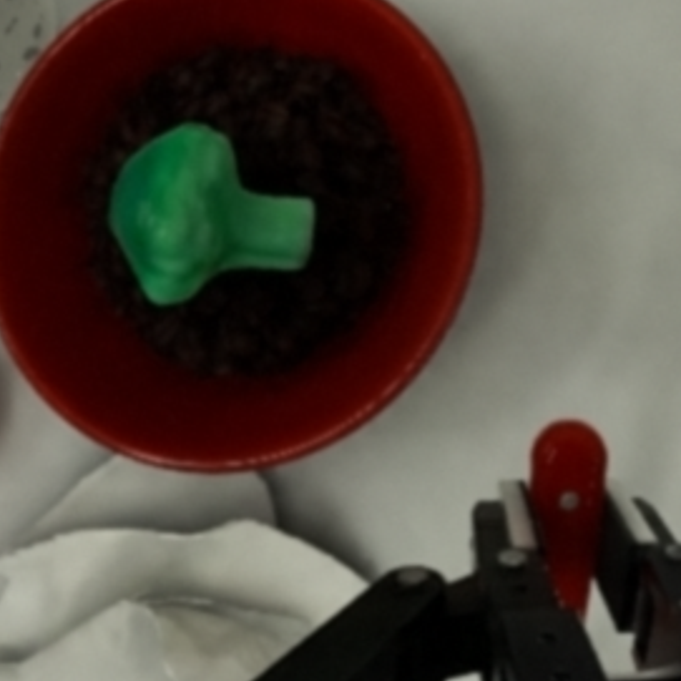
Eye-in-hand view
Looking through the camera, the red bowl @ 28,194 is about 22.3 cm away.
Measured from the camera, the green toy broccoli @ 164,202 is 18.1 cm away.
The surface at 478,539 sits 13.5 cm from the camera.
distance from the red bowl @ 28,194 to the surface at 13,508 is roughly 14.2 cm
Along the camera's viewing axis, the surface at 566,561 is 14.3 cm out.
